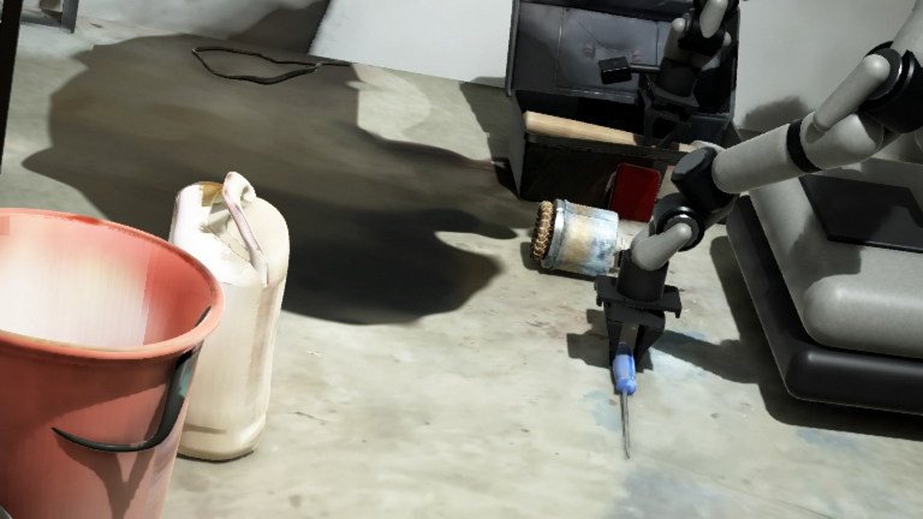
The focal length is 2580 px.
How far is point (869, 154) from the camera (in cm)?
287.4
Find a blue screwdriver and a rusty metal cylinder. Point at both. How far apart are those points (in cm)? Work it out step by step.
Blue screwdriver: pixel (627, 368), depth ≈ 309.5 cm
Rusty metal cylinder: pixel (581, 236), depth ≈ 332.6 cm
Offset across the image ≈ 16.7 cm
Depth offset = 332.6 - 309.5 = 23.1 cm
Distance = √(offset across the image² + depth offset²) = √(16.7² + 23.1²) = 28.5 cm
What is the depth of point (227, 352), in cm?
269.5
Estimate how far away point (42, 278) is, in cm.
259.4
